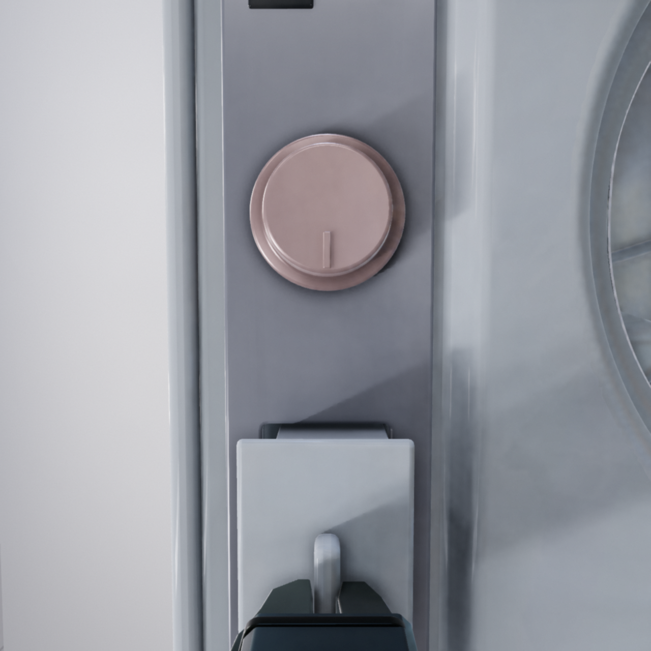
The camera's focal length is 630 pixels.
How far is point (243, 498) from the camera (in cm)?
17.5
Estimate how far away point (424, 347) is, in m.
0.209
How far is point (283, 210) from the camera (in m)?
0.187
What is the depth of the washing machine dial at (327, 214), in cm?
19.7
